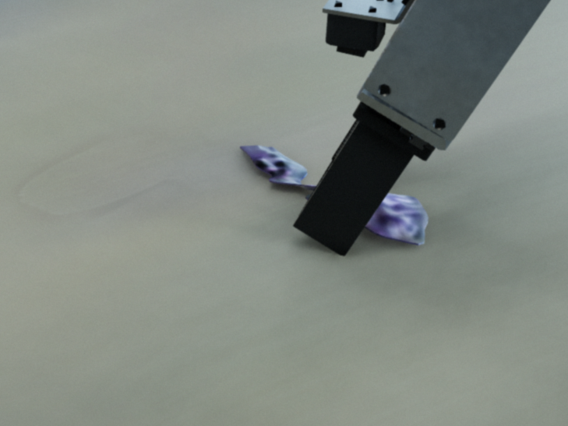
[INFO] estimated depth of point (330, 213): 60.7 centimetres
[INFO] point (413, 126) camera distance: 53.7 centimetres
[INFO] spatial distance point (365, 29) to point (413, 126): 7.1 centimetres
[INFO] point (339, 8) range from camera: 58.7 centimetres
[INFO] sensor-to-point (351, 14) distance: 58.4 centimetres
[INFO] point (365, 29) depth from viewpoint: 58.7 centimetres
